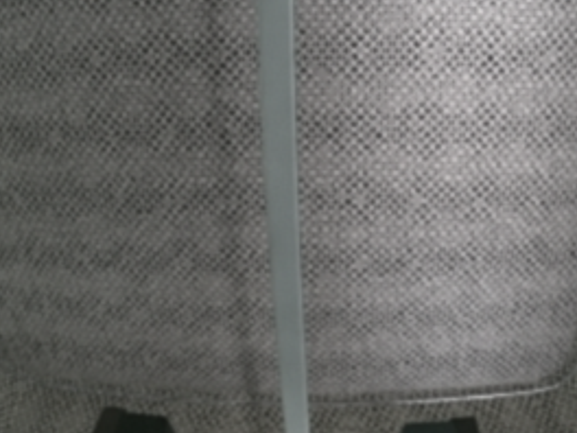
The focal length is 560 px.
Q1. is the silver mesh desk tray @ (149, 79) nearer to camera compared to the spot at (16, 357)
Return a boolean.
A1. true

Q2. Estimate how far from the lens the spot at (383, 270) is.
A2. Maybe 23.2 cm.

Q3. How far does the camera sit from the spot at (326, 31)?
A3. It's about 19.0 cm away.

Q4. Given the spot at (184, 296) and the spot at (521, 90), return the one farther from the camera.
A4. I'd go with the spot at (184, 296).

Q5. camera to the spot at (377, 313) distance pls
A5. Estimated at 24.3 cm.

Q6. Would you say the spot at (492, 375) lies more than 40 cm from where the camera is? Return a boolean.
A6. false

